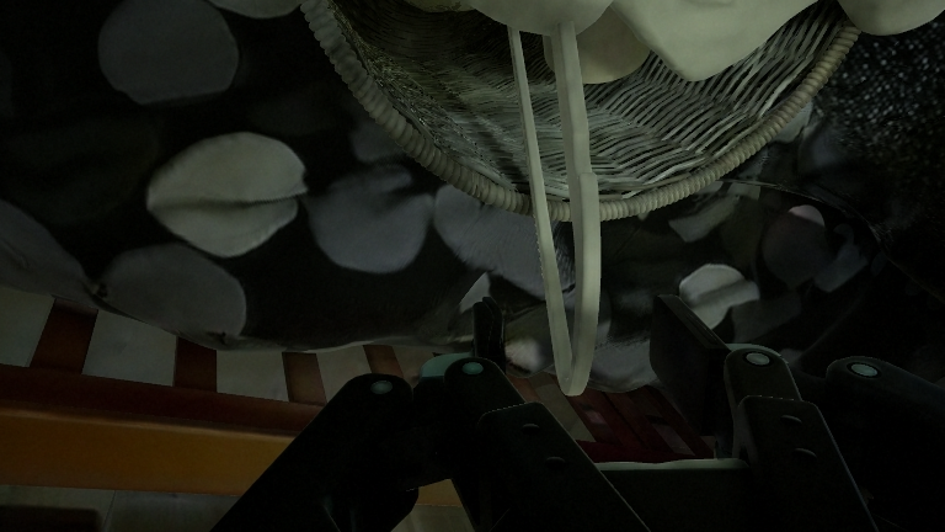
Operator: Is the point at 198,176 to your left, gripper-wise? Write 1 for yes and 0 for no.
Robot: 1
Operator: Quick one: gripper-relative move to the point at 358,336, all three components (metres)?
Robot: 0.127 meters left, then 0.174 meters down, then 0.362 meters forward
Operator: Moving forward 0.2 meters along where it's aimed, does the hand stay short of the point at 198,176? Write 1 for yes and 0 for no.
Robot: 1
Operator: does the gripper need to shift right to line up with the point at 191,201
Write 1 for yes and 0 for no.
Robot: 0
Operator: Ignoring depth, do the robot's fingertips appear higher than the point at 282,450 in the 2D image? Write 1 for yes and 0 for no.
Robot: 1
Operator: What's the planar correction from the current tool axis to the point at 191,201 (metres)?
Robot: 0.238 meters left, then 0.030 meters down
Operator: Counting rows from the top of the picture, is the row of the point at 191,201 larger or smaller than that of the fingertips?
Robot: smaller
